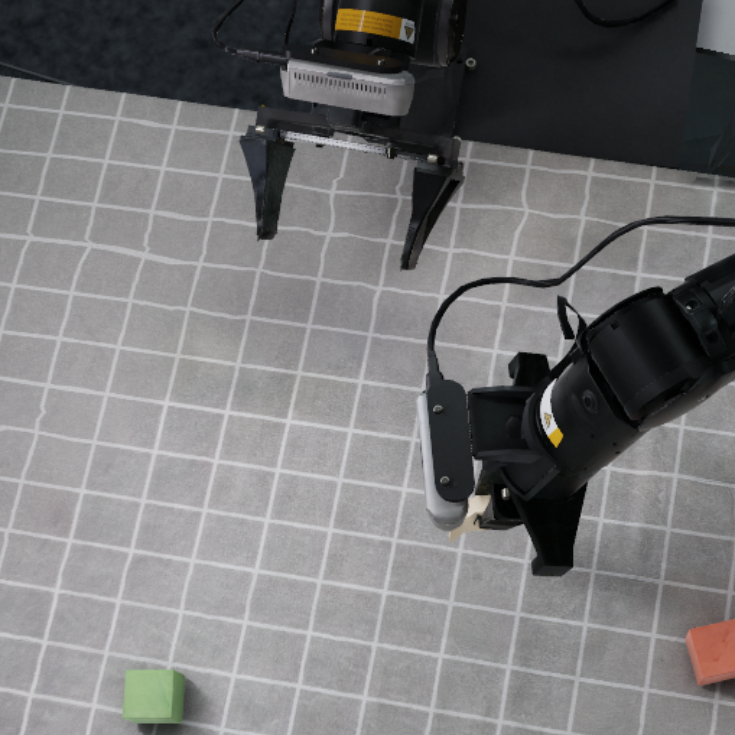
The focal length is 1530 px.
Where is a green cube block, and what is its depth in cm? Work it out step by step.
Position in the image: (150, 696)
Opposite edges: (124, 696), (183, 696)
Apparent span = 183 - 124 = 59 px
True span ~ 4.3 cm
Distance = focal length * true span / apparent span = 1530 * 4.3 / 59 = 111.5 cm
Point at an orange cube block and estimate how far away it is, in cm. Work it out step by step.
Position in the image: (716, 653)
Opposite edges: (712, 623), (726, 679)
Apparent span = sqrt((726 - 712)**2 + (679 - 623)**2) = 58 px
True span ~ 4.0 cm
Distance = focal length * true span / apparent span = 1530 * 4.0 / 58 = 105.5 cm
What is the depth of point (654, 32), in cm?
121.3
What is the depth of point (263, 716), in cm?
107.9
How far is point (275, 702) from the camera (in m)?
1.081
